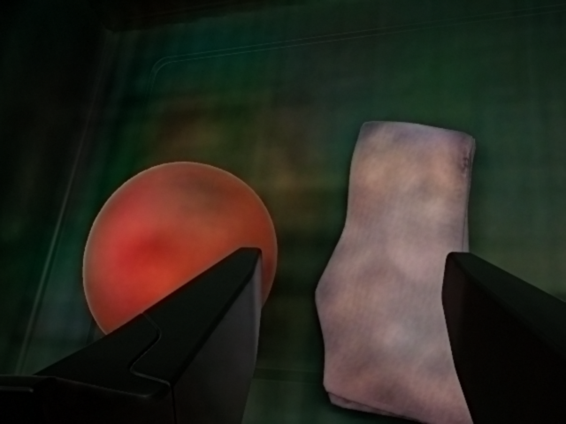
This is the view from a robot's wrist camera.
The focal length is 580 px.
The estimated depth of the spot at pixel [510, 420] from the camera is 7.8 centimeters.
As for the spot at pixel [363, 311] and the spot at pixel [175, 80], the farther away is the spot at pixel [175, 80].
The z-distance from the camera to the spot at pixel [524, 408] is 7.4 centimeters.
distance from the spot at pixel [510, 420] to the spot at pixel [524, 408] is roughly 0.5 centimeters
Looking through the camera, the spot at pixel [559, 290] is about 19.3 centimeters away.
